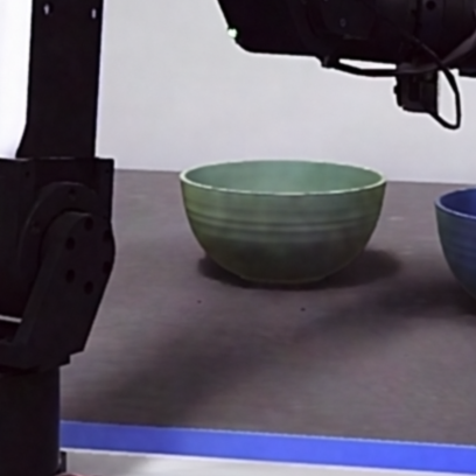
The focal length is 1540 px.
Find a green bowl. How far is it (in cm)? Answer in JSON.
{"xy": [253, 221], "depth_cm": 103.8}
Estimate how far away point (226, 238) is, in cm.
105.2
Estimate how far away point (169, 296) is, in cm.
104.2
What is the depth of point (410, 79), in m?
0.962
